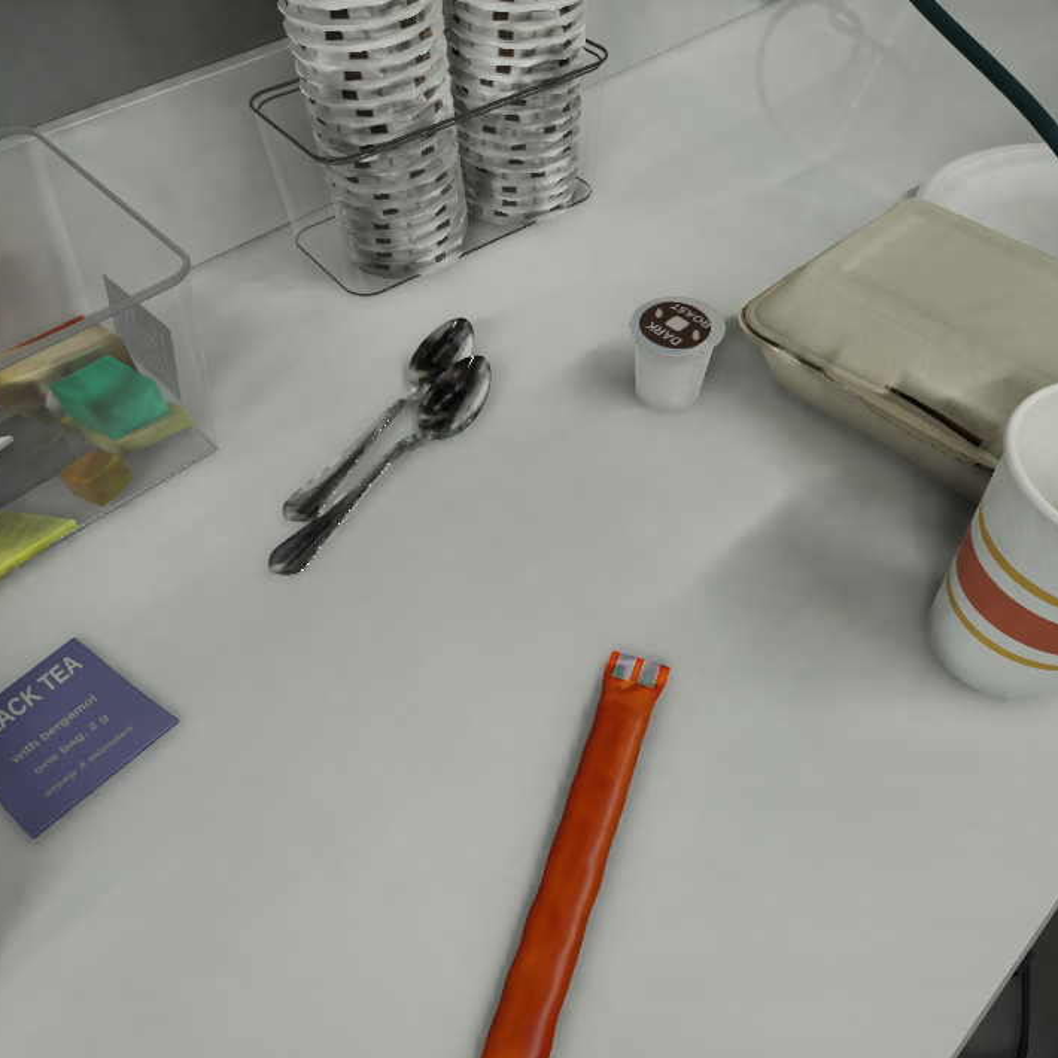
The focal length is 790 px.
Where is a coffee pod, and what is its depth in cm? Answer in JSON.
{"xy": [693, 333], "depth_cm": 42.0}
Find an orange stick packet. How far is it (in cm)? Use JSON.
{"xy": [547, 967], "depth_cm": 27.5}
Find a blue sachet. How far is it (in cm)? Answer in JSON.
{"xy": [76, 723], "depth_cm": 34.3}
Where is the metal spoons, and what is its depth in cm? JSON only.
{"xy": [455, 401], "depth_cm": 45.2}
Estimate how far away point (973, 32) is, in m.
0.74
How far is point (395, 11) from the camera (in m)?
0.41
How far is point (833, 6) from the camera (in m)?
0.78
